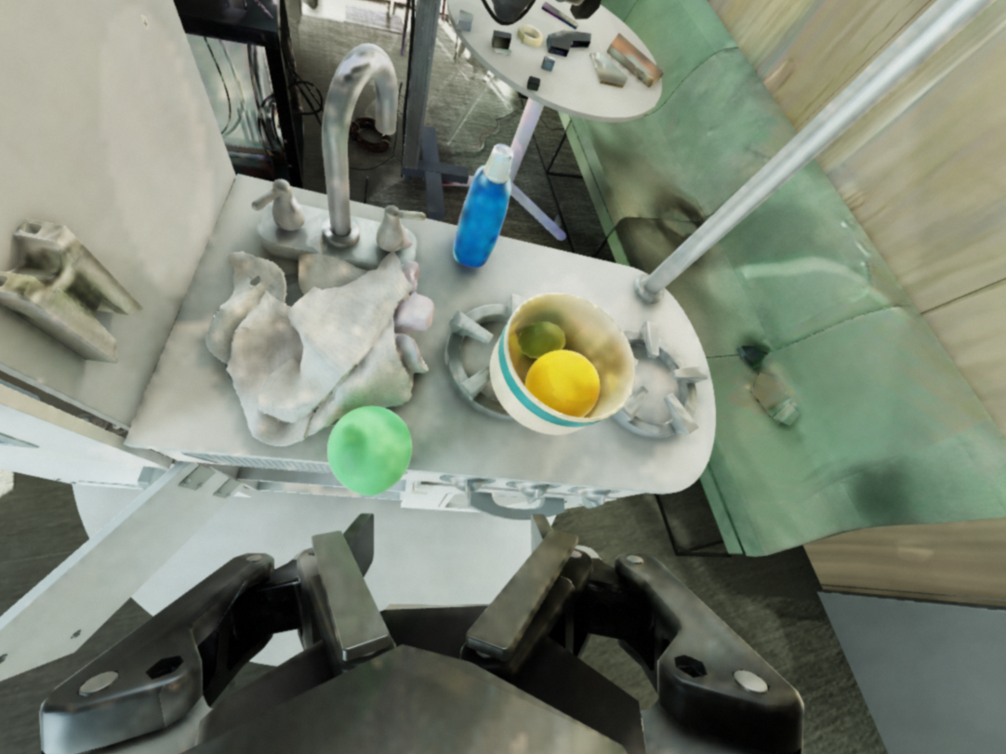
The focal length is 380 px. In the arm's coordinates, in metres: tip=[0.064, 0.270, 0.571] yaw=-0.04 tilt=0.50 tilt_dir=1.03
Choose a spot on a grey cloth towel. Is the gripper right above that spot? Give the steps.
Grey cloth towel: at (359, 319)
Going straight down, the gripper lands at: (387, 540)
Error right in the picture ≈ -0.064 m
Error up in the picture ≈ 0.174 m
Picture right, in the arm's axes = (cos(yaw), sin(yaw)) = (cos(-0.04), sin(-0.04)) = (0.999, -0.040)
Picture up, in the arm's axes = (-sin(yaw), cos(yaw)) = (0.040, 0.999)
Move = error right × picture right + error up × picture up = -0.064 × (0.999, -0.040) + 0.174 × (0.040, 0.999) = (-0.057, 0.176) m
Goal = tip + move = (0.064, 0.270) + (-0.057, 0.176) = (0.007, 0.446) m
Length of the move = √((-0.057)² + 0.176²) = 0.185 m
Lined up (within 0.02 m)? 0.185 ≥ 0.02, so no
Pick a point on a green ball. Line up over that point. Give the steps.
Green ball: at (364, 457)
Going straight down, the gripper lands at: (387, 540)
Error right in the picture ≈ -0.046 m
Error up in the picture ≈ 0.051 m
Picture right, in the arm's axes = (cos(yaw), sin(yaw)) = (cos(-0.04), sin(-0.04)) = (0.999, -0.040)
Picture up, in the arm's axes = (-sin(yaw), cos(yaw)) = (0.040, 0.999)
Move = error right × picture right + error up × picture up = -0.046 × (0.999, -0.040) + 0.051 × (0.040, 0.999) = (-0.044, 0.053) m
Goal = tip + move = (0.064, 0.270) + (-0.044, 0.053) = (0.020, 0.323) m
Length of the move = √((-0.044)² + 0.053²) = 0.069 m
Lined up before the move (within 0.02 m)? 0.069 ≥ 0.02, so no
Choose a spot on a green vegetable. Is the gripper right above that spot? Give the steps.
Green vegetable: at (551, 336)
Going straight down, the gripper lands at: (387, 540)
Error right in the picture ≈ 0.107 m
Error up in the picture ≈ 0.171 m
Picture right, in the arm's axes = (cos(yaw), sin(yaw)) = (cos(-0.04), sin(-0.04)) = (0.999, -0.040)
Picture up, in the arm's axes = (-sin(yaw), cos(yaw)) = (0.040, 0.999)
Move = error right × picture right + error up × picture up = 0.107 × (0.999, -0.040) + 0.171 × (0.040, 0.999) = (0.114, 0.167) m
Goal = tip + move = (0.064, 0.270) + (0.114, 0.167) = (0.178, 0.437) m
Length of the move = √(0.114² + 0.167²) = 0.202 m
Lined up (within 0.02 m)? 0.202 ≥ 0.02, so no
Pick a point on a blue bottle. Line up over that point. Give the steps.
Blue bottle: at (485, 219)
Going straight down, the gripper lands at: (387, 540)
Error right in the picture ≈ 0.044 m
Error up in the picture ≈ 0.293 m
Picture right, in the arm's axes = (cos(yaw), sin(yaw)) = (cos(-0.04), sin(-0.04)) = (0.999, -0.040)
Picture up, in the arm's axes = (-sin(yaw), cos(yaw)) = (0.040, 0.999)
Move = error right × picture right + error up × picture up = 0.044 × (0.999, -0.040) + 0.293 × (0.040, 0.999) = (0.056, 0.291) m
Goal = tip + move = (0.064, 0.270) + (0.056, 0.291) = (0.120, 0.561) m
Length of the move = √(0.056² + 0.291²) = 0.296 m
Lined up before the move (within 0.02 m)? 0.296 ≥ 0.02, so no
